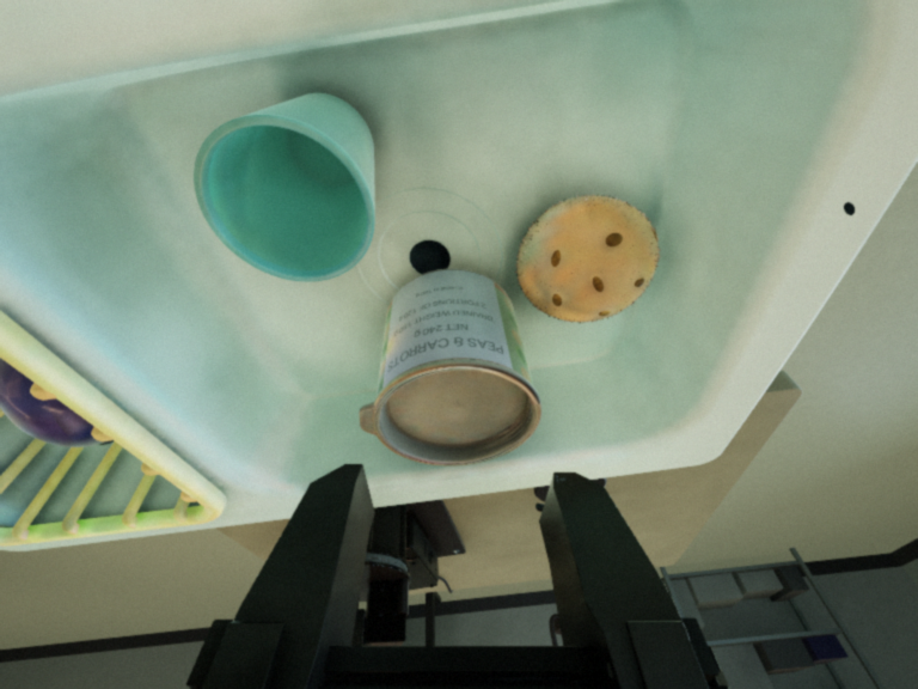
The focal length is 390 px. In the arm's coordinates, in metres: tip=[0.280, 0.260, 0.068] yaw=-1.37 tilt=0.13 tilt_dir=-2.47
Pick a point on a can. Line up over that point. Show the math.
Can: at (479, 319)
Spot straight below the gripper: (450, 375)
Error right in the image ≈ 0.013 m
Error up in the image ≈ 0.012 m
Image right, in the arm's axes = (cos(yaw), sin(yaw)) = (cos(-1.37), sin(-1.37)) = (0.199, -0.980)
Image up, in the arm's axes = (-sin(yaw), cos(yaw)) = (0.980, 0.199)
Move = error right × image right + error up × image up = 0.013 × (0.199, -0.980) + 0.012 × (0.980, 0.199) = (0.014, -0.010) m
New position = tip + move = (0.280, 0.260) + (0.014, -0.010) = (0.294, 0.250) m
Length of the move = √(0.014² + (-0.010)²) = 0.017 m
Lined up before moving (within 0.02 m)? 0.017 < 0.02, so yes
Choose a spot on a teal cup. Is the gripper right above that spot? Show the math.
Teal cup: at (273, 214)
Spot straight below the gripper: (450, 375)
Error right in the image ≈ -0.052 m
Error up in the image ≈ 0.052 m
Image right, in the arm's axes = (cos(yaw), sin(yaw)) = (cos(-1.37), sin(-1.37)) = (0.199, -0.980)
Image up, in the arm's axes = (-sin(yaw), cos(yaw)) = (0.980, 0.199)
Move = error right × image right + error up × image up = -0.052 × (0.199, -0.980) + 0.052 × (0.980, 0.199) = (0.041, 0.061) m
New position = tip + move = (0.280, 0.260) + (0.041, 0.061) = (0.321, 0.321) m
Length of the move = √(0.041² + 0.061²) = 0.073 m
Lined up (within 0.02 m)? 0.073 ≥ 0.02, so no
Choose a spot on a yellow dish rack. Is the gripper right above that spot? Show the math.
Yellow dish rack: at (60, 377)
Spot straight below the gripper: (450, 375)
Error right in the image ≈ -0.118 m
Error up in the image ≈ 0.017 m
Image right, in the arm's axes = (cos(yaw), sin(yaw)) = (cos(-1.37), sin(-1.37)) = (0.199, -0.980)
Image up, in the arm's axes = (-sin(yaw), cos(yaw)) = (0.980, 0.199)
Move = error right × image right + error up × image up = -0.118 × (0.199, -0.980) + 0.017 × (0.980, 0.199) = (-0.007, 0.119) m
New position = tip + move = (0.280, 0.260) + (-0.007, 0.119) = (0.273, 0.379) m
Length of the move = √((-0.007)² + 0.119²) = 0.119 m
Lined up (within 0.02 m)? 0.119 ≥ 0.02, so no
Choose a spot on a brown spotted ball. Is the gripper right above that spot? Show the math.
Brown spotted ball: at (587, 284)
Spot straight below the gripper: (450, 375)
Error right in the image ≈ 0.053 m
Error up in the image ≈ 0.023 m
Image right, in the arm's axes = (cos(yaw), sin(yaw)) = (cos(-1.37), sin(-1.37)) = (0.199, -0.980)
Image up, in the arm's axes = (-sin(yaw), cos(yaw)) = (0.980, 0.199)
Move = error right × image right + error up × image up = 0.053 × (0.199, -0.980) + 0.023 × (0.980, 0.199) = (0.033, -0.047) m
New position = tip + move = (0.280, 0.260) + (0.033, -0.047) = (0.313, 0.213) m
Length of the move = √(0.033² + (-0.047)²) = 0.057 m
Lined up (within 0.02 m)? 0.057 ≥ 0.02, so no
